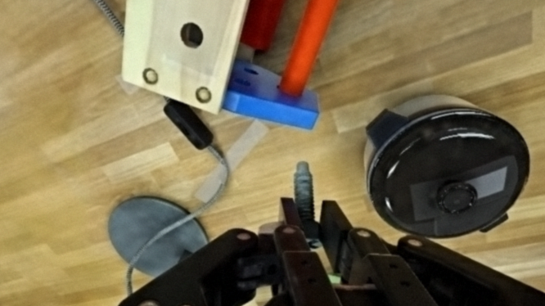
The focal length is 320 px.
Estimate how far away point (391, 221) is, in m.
0.30
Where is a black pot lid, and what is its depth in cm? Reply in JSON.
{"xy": [427, 198], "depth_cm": 27.4}
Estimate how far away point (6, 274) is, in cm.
56.5
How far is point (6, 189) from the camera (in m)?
0.46
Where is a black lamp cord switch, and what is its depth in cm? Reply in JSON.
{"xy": [180, 109], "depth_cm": 33.4}
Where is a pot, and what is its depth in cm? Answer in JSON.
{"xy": [396, 119], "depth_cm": 26.7}
